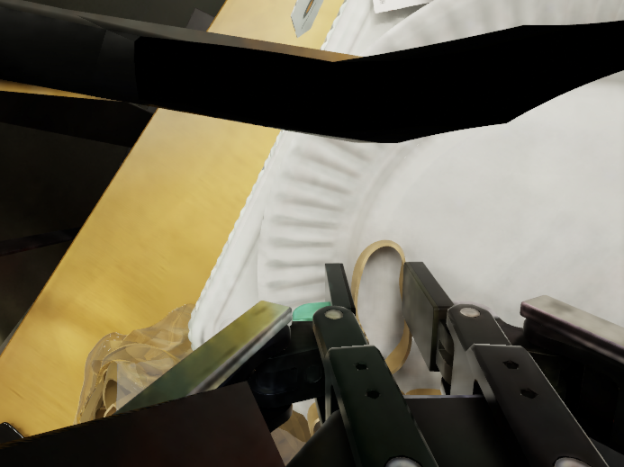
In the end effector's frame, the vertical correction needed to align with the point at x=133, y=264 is 6.5 cm down.
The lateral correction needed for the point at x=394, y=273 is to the right.
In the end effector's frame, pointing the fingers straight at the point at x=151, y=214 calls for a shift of 14.3 cm left and 2.5 cm down.
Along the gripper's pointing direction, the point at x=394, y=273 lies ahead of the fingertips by 1.2 cm.
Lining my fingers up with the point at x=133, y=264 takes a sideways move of 15.8 cm left.
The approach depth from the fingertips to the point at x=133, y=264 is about 17.5 cm.
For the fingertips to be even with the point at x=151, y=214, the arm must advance 18.3 cm.
